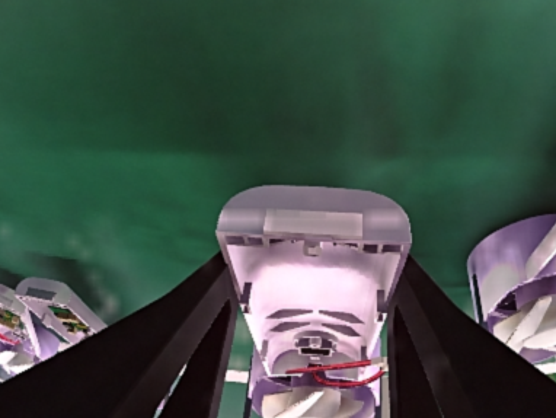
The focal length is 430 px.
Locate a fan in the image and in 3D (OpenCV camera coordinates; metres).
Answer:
[309,249], at (0.007, 0.009, 0.092)

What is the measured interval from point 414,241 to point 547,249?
0.06 metres

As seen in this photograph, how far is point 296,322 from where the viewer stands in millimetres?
159

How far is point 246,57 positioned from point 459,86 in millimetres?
63

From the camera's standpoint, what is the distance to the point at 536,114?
120 millimetres

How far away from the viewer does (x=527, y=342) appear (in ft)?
0.51

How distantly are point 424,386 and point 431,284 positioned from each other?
26mm

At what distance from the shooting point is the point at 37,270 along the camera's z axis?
0.26m

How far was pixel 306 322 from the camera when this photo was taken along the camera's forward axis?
0.521 ft

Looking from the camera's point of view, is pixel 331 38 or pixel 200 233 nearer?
pixel 331 38

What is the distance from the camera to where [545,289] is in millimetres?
157

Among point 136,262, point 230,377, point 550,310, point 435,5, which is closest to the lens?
point 435,5

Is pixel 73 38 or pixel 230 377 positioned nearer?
pixel 73 38

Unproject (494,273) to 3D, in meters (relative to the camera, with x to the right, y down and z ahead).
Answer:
(0.087, 0.028, 0.161)

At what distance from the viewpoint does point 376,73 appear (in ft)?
0.38

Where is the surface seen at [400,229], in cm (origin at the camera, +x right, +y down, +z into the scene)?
(2.5, 0.5, 8.8)

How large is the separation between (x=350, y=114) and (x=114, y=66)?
76mm

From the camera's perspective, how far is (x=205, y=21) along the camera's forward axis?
0.359 ft
